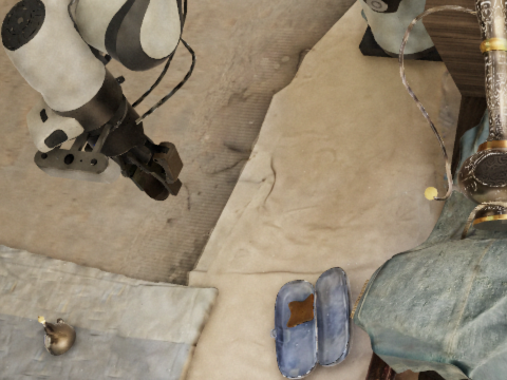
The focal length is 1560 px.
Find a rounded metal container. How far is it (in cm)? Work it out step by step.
Position in the image: (59, 339)
Edges: (43, 336), (74, 329)
Size in the image = √((74 - 43)² + (336 - 329)²) = 32 px
True size ≈ 4.8 cm
Distance = focal length × true size / size in the image = 1560 × 4.8 / 32 = 234.0 cm
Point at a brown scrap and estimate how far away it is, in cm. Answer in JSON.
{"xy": [297, 312], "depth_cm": 223.5}
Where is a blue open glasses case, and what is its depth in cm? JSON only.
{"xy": [335, 329], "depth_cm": 219.3}
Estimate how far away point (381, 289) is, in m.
1.856
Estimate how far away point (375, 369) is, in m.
2.099
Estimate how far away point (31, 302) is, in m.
2.436
